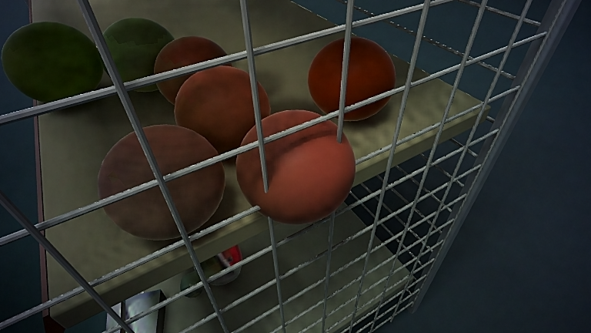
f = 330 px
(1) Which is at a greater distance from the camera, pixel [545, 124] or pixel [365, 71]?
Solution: Pixel [545, 124]
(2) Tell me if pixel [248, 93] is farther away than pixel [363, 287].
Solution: No
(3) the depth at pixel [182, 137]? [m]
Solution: Around 0.202 metres
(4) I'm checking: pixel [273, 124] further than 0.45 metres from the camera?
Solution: No
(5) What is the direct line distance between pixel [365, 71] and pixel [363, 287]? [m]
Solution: Around 0.413 metres
